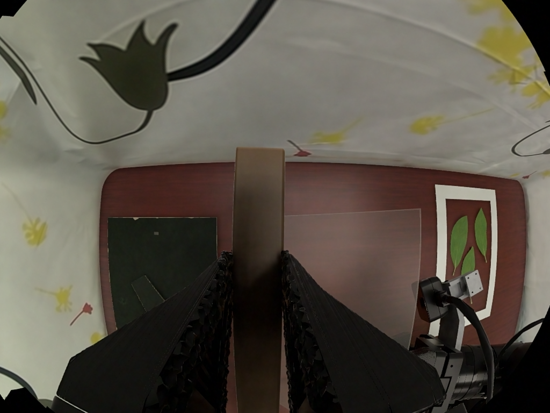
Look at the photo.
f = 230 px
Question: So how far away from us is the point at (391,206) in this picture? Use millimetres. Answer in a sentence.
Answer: The range from the camera to the point at (391,206) is 333 mm.

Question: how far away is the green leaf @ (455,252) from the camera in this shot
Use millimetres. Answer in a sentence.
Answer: The green leaf @ (455,252) lies at roughly 325 mm from the camera.

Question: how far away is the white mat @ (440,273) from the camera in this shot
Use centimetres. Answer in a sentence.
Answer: The white mat @ (440,273) has a depth from the camera of 32.0 cm.

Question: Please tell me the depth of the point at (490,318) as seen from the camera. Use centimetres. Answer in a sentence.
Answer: The point at (490,318) sits 31.2 cm from the camera.

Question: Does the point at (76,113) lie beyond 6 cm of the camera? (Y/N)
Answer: Y

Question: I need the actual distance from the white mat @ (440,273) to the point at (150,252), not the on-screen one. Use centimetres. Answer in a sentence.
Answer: Going straight from the white mat @ (440,273) to the point at (150,252) covers 49.0 cm.

